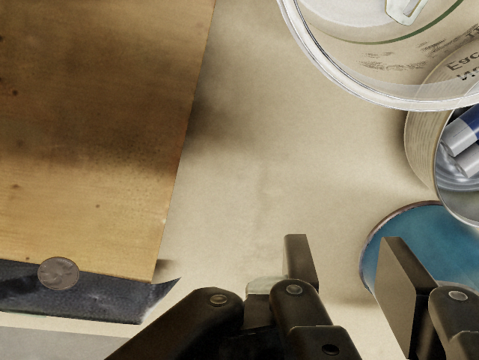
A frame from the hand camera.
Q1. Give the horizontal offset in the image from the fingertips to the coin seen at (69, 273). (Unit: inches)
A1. left by 4.4 in

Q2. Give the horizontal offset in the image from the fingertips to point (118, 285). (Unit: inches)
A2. left by 3.6 in

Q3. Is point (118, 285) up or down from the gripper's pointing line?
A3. down

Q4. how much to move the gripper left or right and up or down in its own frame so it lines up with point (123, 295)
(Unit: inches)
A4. left by 3.5 in and down by 1.8 in

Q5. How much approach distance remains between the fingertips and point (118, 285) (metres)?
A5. 0.057 m

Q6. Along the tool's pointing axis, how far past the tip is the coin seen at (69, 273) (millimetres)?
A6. 50 mm

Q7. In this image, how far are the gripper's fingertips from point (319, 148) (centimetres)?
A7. 8.7 cm

